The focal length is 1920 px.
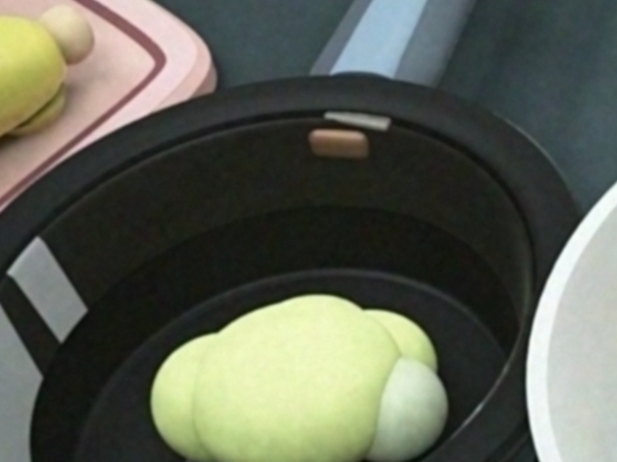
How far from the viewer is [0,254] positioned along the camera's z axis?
1.086 feet

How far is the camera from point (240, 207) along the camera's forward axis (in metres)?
0.351

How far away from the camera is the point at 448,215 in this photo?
0.334 meters

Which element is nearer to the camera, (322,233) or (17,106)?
(322,233)

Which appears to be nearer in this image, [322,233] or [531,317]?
[531,317]

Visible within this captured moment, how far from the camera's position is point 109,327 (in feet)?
1.149

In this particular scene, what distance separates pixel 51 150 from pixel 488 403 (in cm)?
14.8

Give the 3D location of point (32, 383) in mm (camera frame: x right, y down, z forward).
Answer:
(-48, 26, 331)

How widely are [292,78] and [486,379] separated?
6.5cm

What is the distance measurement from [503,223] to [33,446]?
89 mm

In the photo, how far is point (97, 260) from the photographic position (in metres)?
0.344

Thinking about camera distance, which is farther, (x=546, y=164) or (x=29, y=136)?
(x=29, y=136)

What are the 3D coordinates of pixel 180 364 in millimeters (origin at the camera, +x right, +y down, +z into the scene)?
(-21, 22, 318)

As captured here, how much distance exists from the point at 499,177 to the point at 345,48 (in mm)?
50

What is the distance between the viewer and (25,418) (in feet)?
1.069

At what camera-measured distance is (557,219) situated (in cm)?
30.3

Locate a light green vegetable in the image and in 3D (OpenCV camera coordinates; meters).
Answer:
[251, 405], at (-0.009, 0.028, 0.305)

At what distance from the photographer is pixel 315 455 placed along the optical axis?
1.000ft
